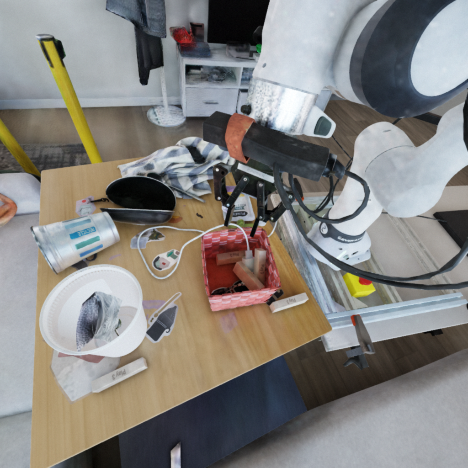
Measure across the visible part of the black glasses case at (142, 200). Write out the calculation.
Real span ≈ 16.2 cm
Opposite edges: (106, 195), (175, 205)
Apparent span = sqrt((175 - 106)^2 + (205 - 195)^2) = 70 px
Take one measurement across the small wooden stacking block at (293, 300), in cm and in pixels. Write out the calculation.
Real span ≈ 7.9 cm
Opposite edges: (270, 308), (307, 296)
Apparent span = sqrt((307 - 270)^2 + (308 - 296)^2) = 39 px
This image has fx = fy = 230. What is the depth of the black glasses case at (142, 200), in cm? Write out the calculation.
Depth = focal length * real span / apparent span = 230 * 16.2 / 70 = 53.2 cm
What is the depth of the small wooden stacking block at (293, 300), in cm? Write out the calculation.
Depth = focal length * real span / apparent span = 230 * 7.9 / 39 = 46.6 cm
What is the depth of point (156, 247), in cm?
51.1
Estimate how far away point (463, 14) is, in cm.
16.6
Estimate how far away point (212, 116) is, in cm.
25.8
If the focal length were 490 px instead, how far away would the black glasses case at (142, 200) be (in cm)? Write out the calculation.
Depth = focal length * real span / apparent span = 490 * 16.2 / 70 = 113.4 cm
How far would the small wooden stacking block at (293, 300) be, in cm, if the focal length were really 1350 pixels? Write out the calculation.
Depth = focal length * real span / apparent span = 1350 * 7.9 / 39 = 273.5 cm
